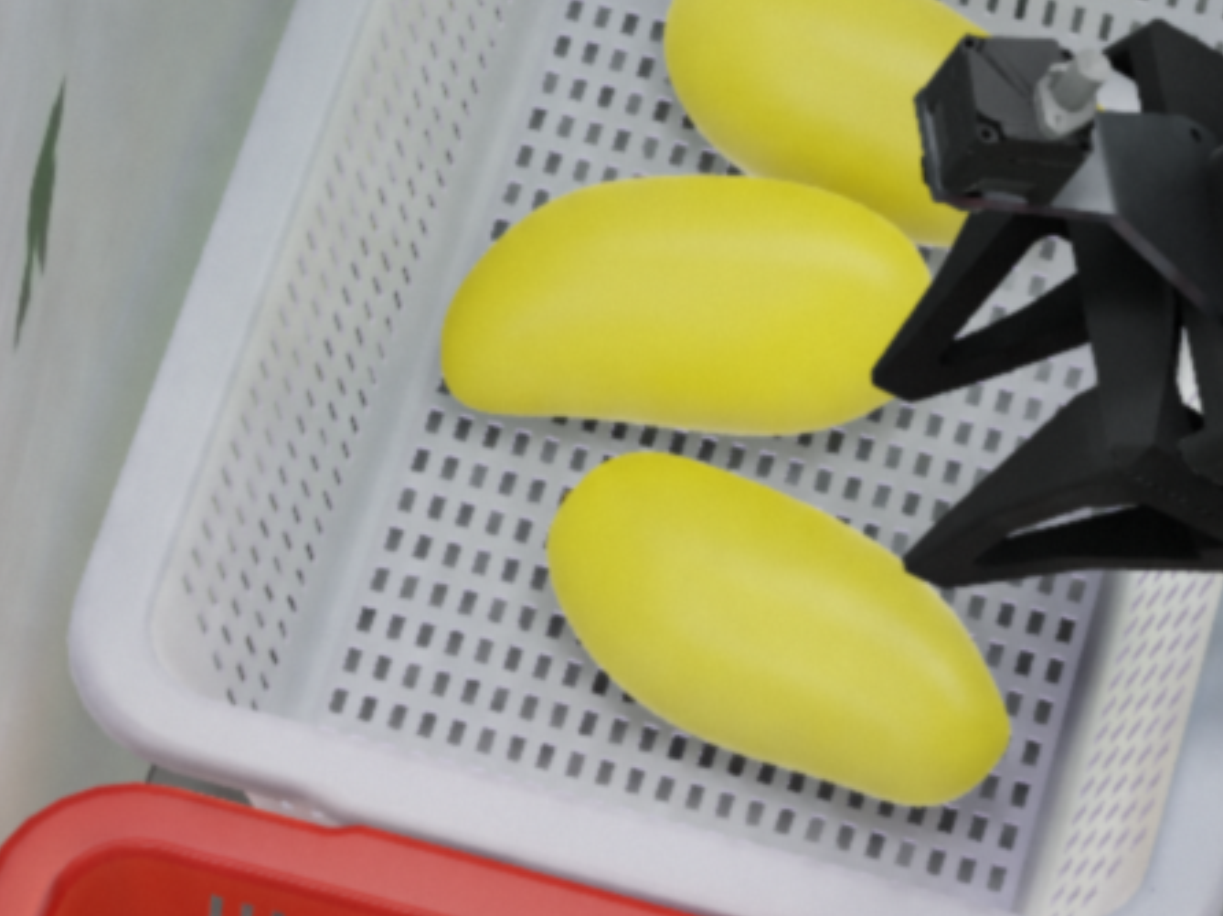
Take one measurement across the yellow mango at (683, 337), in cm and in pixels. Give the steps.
True span ≈ 6.2 cm
Opposite edges: (675, 427), (698, 176)
Span in the image = sqrt((698 - 675)^2 + (427 - 176)^2) = 252 px
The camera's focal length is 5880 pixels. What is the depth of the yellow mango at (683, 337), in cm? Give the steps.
Distance from the camera = focal length * true span / span in the image = 5880 * 6.2 / 252 = 144.7 cm
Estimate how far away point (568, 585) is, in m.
1.414
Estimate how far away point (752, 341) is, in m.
1.433
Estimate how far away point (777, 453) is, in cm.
147.2
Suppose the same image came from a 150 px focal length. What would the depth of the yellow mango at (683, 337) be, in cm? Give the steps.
Distance from the camera = focal length * true span / span in the image = 150 * 6.2 / 252 = 3.7 cm
